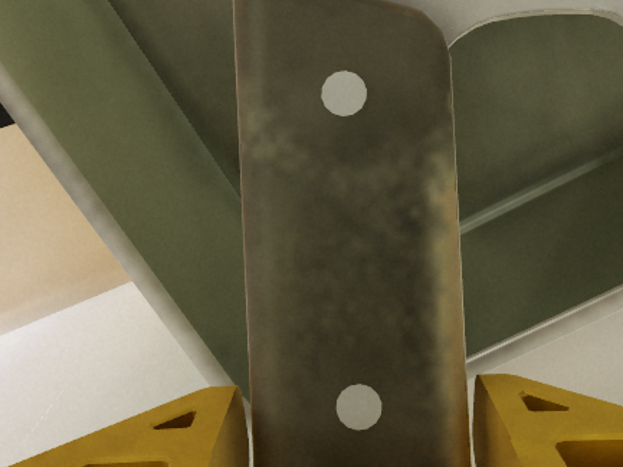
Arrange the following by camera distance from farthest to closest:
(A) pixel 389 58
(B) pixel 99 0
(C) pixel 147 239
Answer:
(B) pixel 99 0 > (C) pixel 147 239 > (A) pixel 389 58

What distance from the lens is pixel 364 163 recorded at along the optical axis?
8.2 centimetres

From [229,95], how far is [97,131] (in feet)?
0.146

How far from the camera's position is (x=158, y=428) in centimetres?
8.2

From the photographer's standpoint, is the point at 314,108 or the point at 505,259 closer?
the point at 314,108

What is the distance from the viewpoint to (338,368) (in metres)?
0.083

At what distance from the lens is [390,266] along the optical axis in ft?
0.269

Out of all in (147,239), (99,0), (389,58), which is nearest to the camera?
(389,58)

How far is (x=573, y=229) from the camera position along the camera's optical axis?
0.531ft

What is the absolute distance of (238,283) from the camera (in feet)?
0.564

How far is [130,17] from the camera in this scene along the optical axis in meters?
0.177

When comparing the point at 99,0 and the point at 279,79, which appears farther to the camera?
the point at 99,0

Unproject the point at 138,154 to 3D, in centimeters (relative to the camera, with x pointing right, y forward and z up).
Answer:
(-4.1, 15.9, 1.9)

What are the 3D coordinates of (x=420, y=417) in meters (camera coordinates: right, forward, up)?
(0.013, 0.082, -0.022)

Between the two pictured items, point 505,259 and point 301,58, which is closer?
point 301,58

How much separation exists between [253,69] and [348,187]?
1.9cm

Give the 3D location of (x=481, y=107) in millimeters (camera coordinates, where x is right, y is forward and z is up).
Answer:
(46, 179, 34)

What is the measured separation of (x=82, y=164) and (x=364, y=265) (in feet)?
0.265

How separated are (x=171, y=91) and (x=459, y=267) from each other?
12.0 cm

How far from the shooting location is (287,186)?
83 millimetres

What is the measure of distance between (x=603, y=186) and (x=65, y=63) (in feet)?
0.436

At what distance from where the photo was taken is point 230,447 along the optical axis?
85 mm
